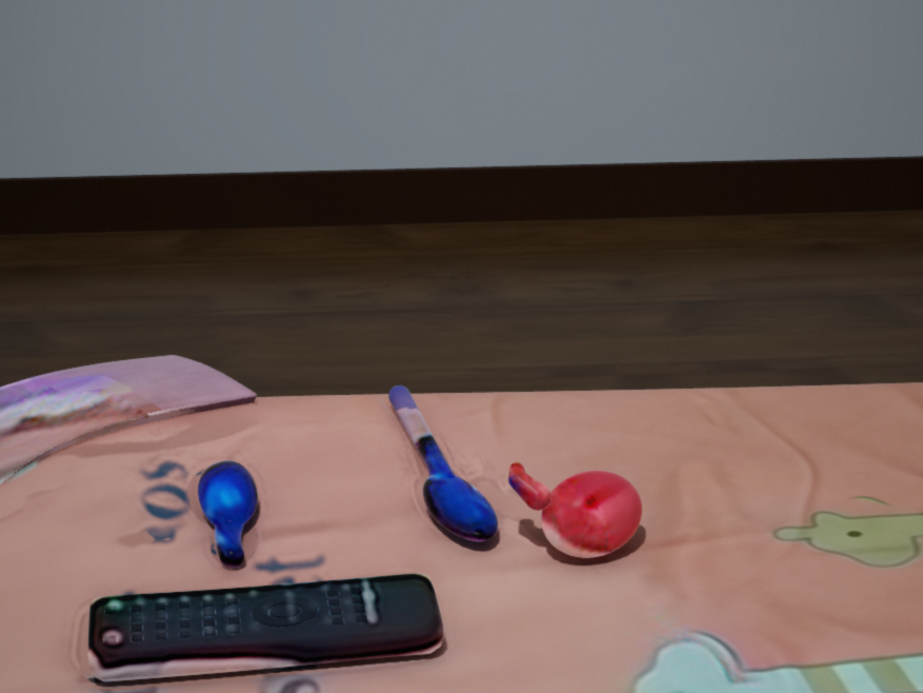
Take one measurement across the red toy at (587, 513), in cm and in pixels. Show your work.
Real span ≈ 5.9 cm
Edges: (530, 508), (640, 518)
Apparent span = √((640 − 530)² + (518 − 508)²) = 110 px
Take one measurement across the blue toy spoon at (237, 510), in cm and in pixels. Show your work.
Real span ≈ 2.8 cm
Edges: (209, 521), (257, 503)
Apparent span = √((257 − 209)² + (521 − 503)²) = 51 px
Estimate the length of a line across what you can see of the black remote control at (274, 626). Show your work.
Real span ≈ 16.7 cm
Edges: (88, 640), (440, 614)
Apparent span = √((440 − 88)² + (640 − 614)²) = 353 px
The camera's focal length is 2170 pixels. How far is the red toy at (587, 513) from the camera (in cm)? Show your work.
Depth = focal length × real span / apparent span = 2170 × 5.9 / 110 = 116.4 cm
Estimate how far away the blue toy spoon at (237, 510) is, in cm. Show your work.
Depth = focal length × real span / apparent span = 2170 × 2.8 / 51 = 119.1 cm
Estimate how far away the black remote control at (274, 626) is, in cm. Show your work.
Depth = focal length × real span / apparent span = 2170 × 16.7 / 353 = 102.7 cm
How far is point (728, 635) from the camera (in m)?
1.05
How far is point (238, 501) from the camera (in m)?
1.14
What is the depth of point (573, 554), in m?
1.11
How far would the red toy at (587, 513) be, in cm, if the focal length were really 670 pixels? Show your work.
Depth = focal length × real span / apparent span = 670 × 5.9 / 110 = 35.9 cm
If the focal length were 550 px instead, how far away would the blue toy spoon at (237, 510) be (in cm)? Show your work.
Depth = focal length × real span / apparent span = 550 × 2.8 / 51 = 30.2 cm
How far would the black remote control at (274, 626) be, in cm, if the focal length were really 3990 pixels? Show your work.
Depth = focal length × real span / apparent span = 3990 × 16.7 / 353 = 188.8 cm
